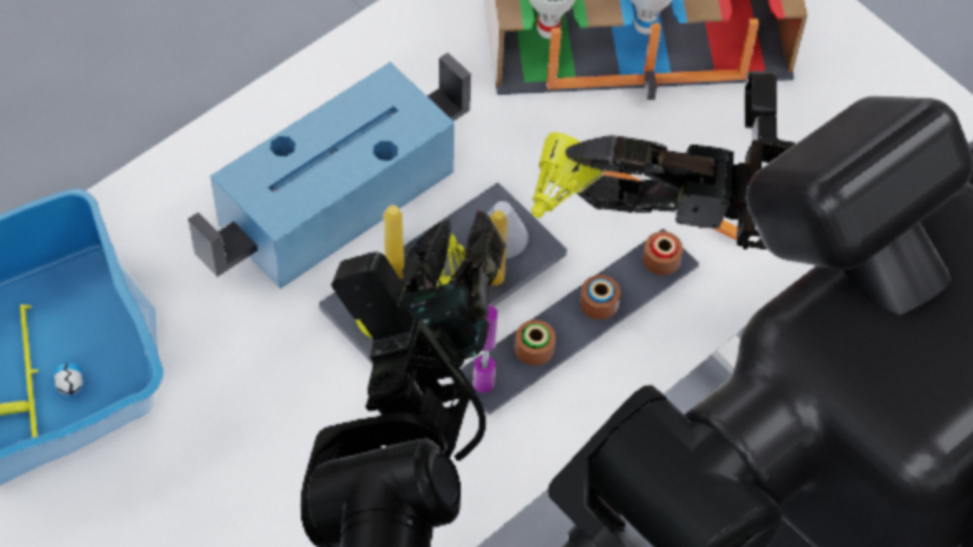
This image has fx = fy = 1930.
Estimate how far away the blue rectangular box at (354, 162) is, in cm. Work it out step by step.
Real size ≈ 35.7 cm
Edge pixels: (201, 260), (470, 88)
Size in the image = √((470 - 201)² + (260 - 88)²) = 319 px
Depth = focal length × real size / size in the image = 1930 × 35.7 / 319 = 216.0 cm
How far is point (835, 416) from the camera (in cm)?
141.3
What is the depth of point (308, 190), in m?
2.02
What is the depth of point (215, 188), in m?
2.03
